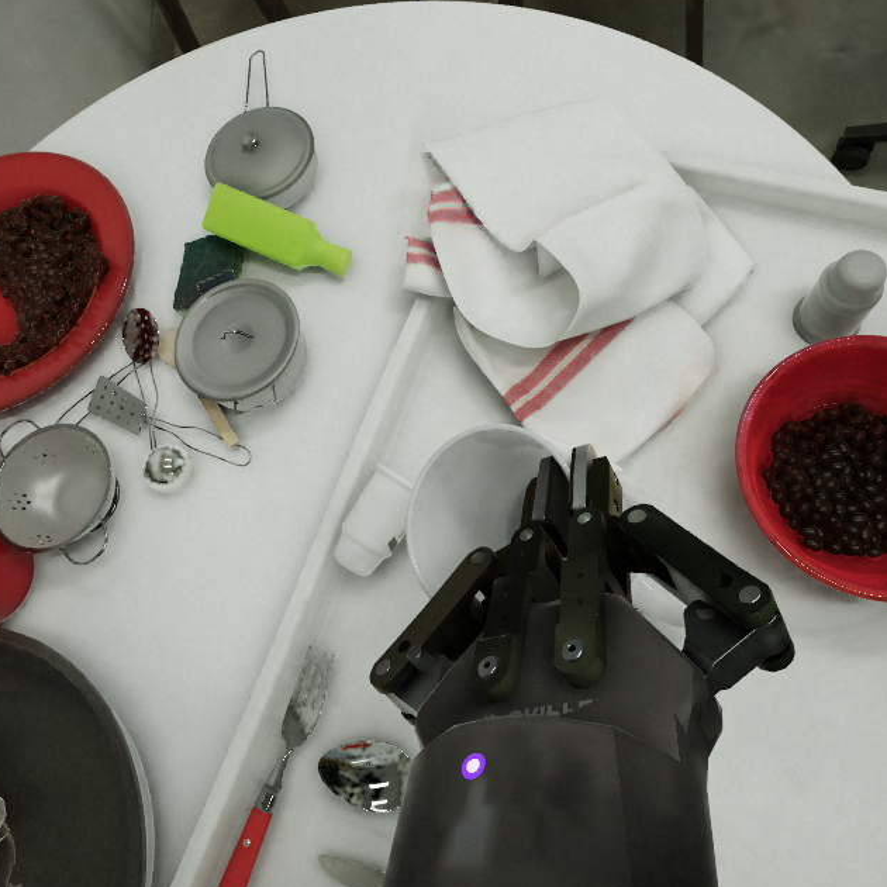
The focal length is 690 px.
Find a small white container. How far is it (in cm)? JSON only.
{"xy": [379, 541], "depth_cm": 45.3}
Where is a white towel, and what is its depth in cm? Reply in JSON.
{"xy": [549, 268], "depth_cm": 48.1}
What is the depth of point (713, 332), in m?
0.500
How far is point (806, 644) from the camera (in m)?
0.429
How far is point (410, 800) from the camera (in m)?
0.155
